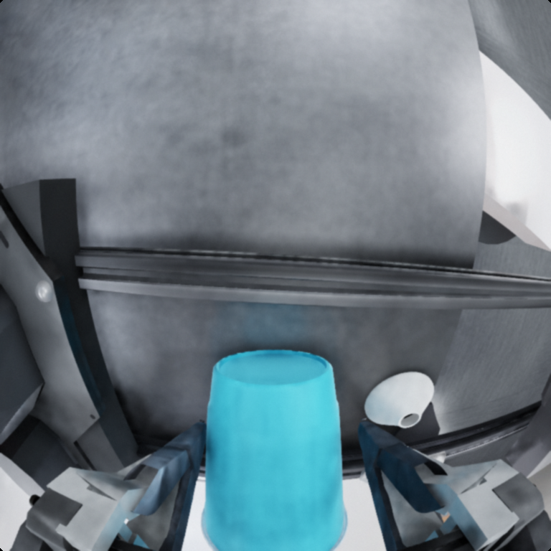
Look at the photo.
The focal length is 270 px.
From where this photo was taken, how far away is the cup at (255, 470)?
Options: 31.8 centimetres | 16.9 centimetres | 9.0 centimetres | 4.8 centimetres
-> 9.0 centimetres
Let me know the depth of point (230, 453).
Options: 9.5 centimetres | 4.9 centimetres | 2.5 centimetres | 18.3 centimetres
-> 9.5 centimetres
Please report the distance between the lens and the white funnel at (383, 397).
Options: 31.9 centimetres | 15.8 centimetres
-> 15.8 centimetres
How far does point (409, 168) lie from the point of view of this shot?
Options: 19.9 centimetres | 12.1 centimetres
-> 12.1 centimetres
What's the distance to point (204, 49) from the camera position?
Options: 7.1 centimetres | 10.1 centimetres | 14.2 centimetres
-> 10.1 centimetres
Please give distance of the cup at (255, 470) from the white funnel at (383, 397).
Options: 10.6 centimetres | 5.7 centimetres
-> 10.6 centimetres
